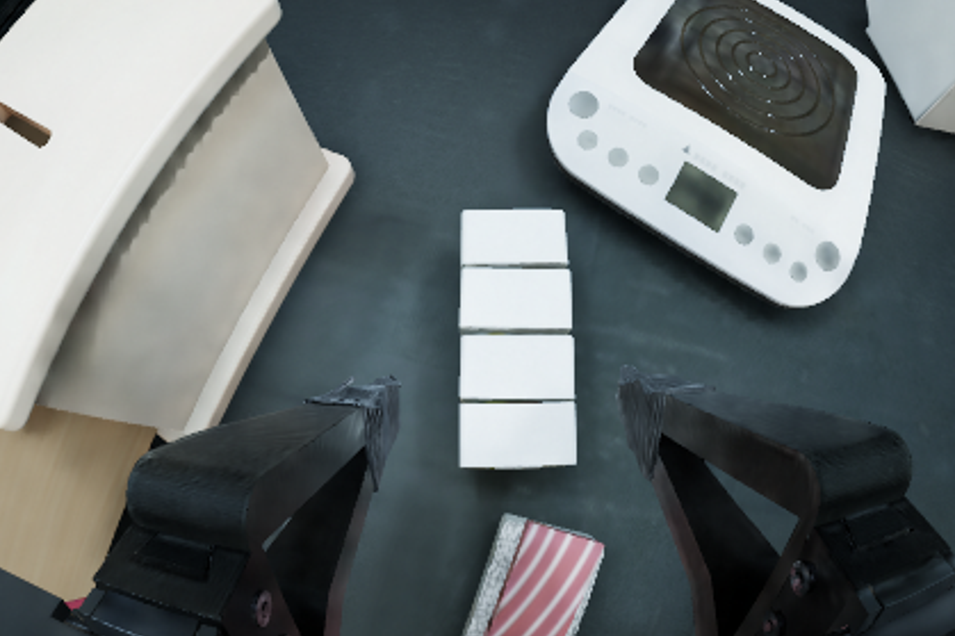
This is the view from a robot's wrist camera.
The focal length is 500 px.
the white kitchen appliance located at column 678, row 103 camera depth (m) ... 0.20
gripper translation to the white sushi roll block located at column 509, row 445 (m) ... right by 0.00; down by 0.03; forward by 0.01
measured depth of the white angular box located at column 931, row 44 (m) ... 0.21
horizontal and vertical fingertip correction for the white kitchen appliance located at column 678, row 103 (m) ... right by 0.08; up by 0.08
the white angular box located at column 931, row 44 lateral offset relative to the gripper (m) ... right by 0.28
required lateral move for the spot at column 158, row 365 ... left
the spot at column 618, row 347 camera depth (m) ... 0.20
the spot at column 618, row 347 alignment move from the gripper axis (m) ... right by 0.05; down by 0.02
